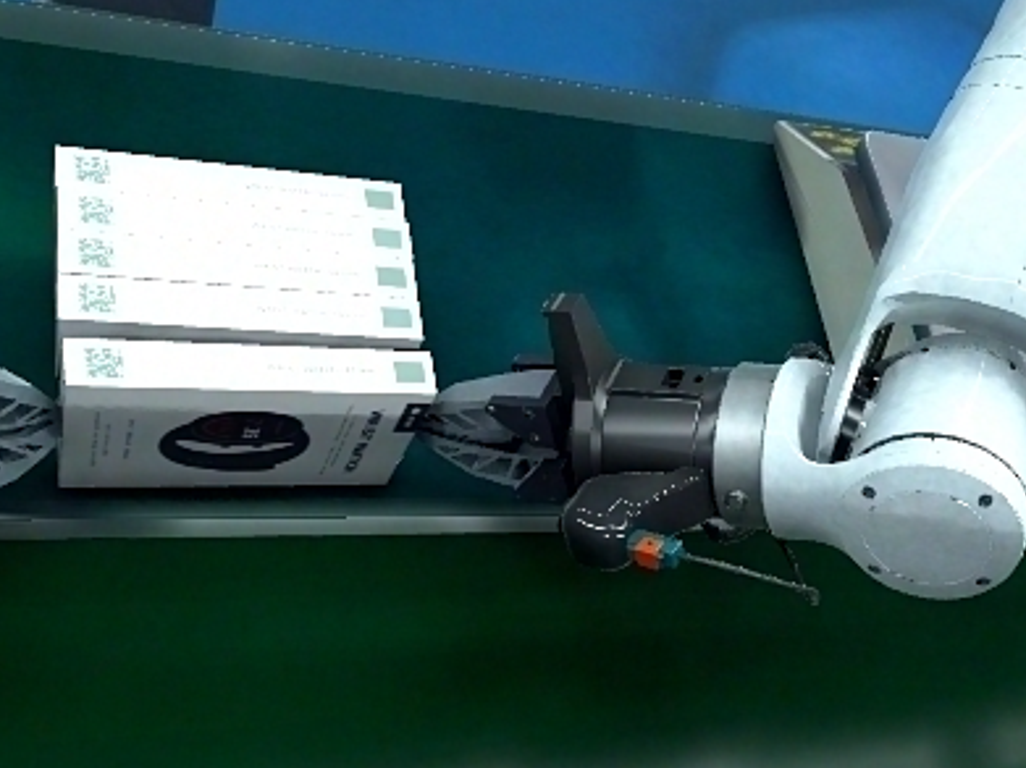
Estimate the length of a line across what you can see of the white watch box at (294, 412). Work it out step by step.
Physical size ≈ 16.3 cm
Endpoints: (60, 412), (427, 412)
Apparent size = 427 - 60 = 367 px
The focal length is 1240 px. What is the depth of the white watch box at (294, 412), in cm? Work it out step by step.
Depth = focal length × physical size / apparent size = 1240 × 16.3 / 367 = 55.1 cm
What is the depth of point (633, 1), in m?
2.08
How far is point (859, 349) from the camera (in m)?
0.51
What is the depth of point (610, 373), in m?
0.56
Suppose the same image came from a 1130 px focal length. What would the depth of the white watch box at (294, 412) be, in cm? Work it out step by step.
Depth = focal length × physical size / apparent size = 1130 × 16.3 / 367 = 50.2 cm
